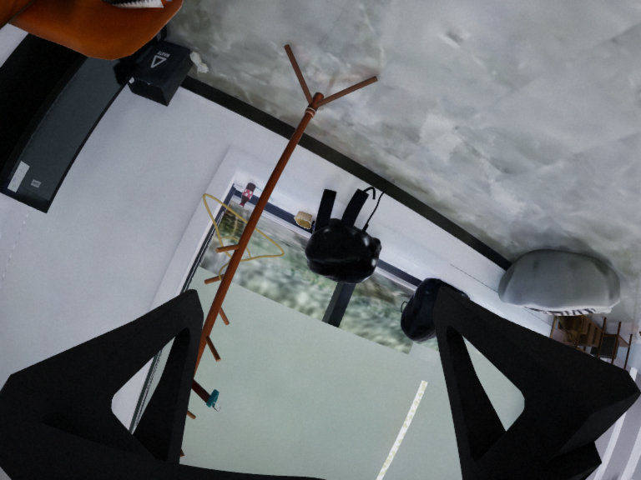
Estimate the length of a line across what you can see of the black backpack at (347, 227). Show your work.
Actual span: about 51.6 cm
Edges: (335, 281), (357, 188)
Span in the image = sqrt((357 - 335)^2 + (281 - 188)^2) = 96 px
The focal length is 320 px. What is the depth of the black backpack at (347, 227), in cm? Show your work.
Depth = focal length * actual span / span in the image = 320 * 51.6 / 96 = 172.0 cm
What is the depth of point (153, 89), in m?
1.433
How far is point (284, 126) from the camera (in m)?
1.747
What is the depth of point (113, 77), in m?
1.055
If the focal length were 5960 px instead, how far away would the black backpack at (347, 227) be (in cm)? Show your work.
Depth = focal length * actual span / span in the image = 5960 * 51.6 / 96 = 3203.5 cm
